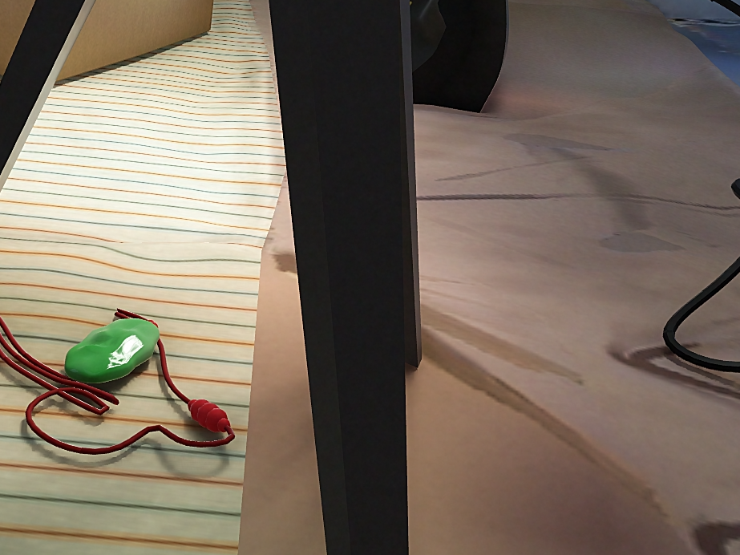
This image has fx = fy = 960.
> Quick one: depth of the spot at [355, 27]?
around 13.6 centimeters
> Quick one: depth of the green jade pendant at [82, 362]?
around 21.4 centimeters
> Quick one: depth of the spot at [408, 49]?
around 18.6 centimeters
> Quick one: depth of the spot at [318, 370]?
around 14.4 centimeters
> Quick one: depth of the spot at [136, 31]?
around 45.6 centimeters
